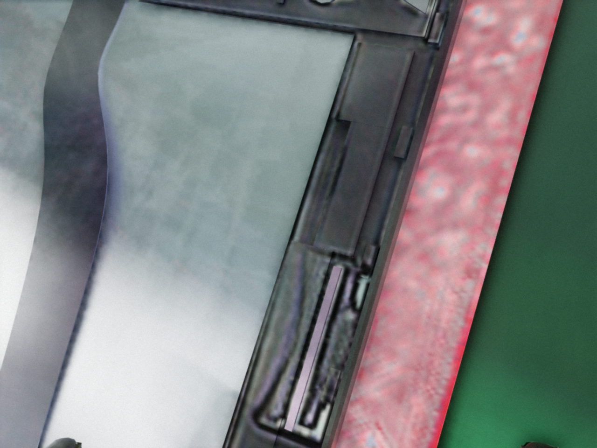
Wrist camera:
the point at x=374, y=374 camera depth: 12 cm.
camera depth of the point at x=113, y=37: 15 cm.
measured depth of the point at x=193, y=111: 14 cm.
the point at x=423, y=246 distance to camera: 12 cm.
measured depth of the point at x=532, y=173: 12 cm.
